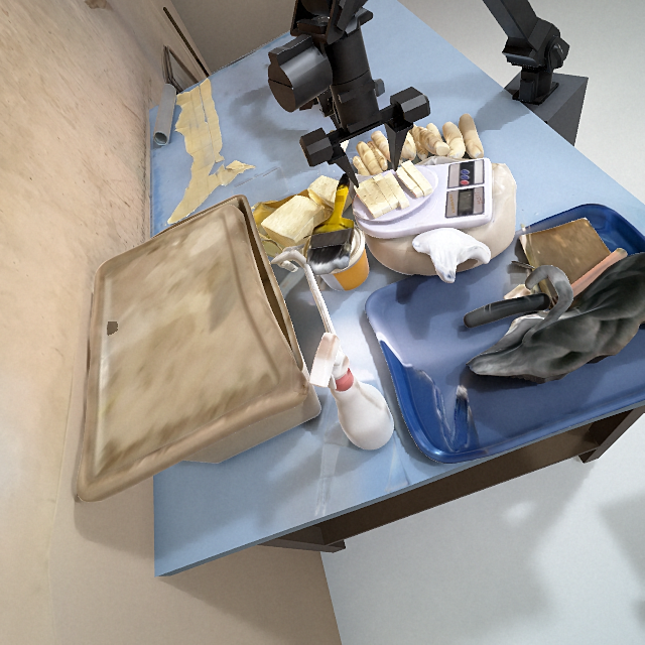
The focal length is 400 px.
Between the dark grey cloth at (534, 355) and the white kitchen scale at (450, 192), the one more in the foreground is the dark grey cloth.
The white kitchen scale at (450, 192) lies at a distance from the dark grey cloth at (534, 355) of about 298 mm.
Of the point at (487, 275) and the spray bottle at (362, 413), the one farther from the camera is the point at (487, 275).
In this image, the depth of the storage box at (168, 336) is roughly 567 mm.
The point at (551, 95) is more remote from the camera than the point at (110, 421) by 291 mm.
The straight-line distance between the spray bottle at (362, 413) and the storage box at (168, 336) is 292 mm.
